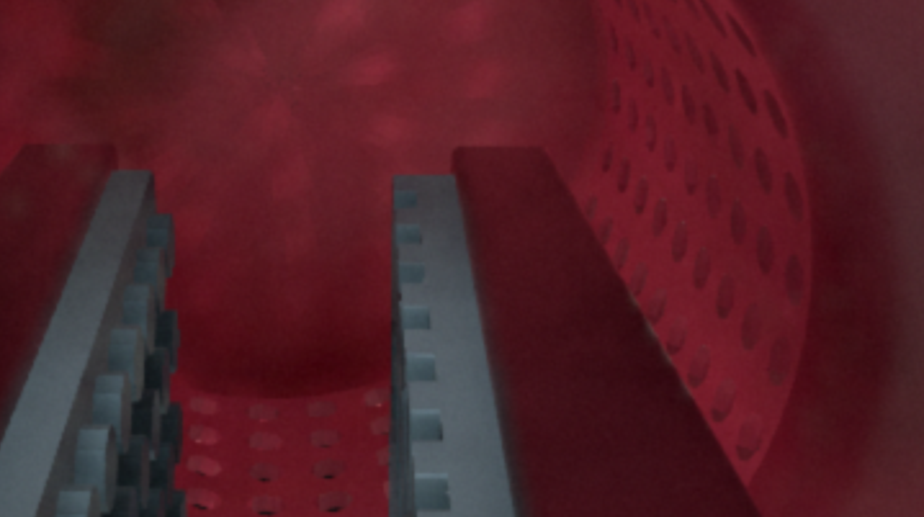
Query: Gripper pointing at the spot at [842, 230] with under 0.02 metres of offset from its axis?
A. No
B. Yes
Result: A. No
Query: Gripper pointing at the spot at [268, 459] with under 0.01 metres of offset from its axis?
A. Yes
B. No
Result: B. No
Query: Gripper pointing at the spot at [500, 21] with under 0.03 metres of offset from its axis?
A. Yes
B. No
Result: A. Yes
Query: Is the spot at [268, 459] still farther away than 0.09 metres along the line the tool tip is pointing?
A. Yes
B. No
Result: B. No
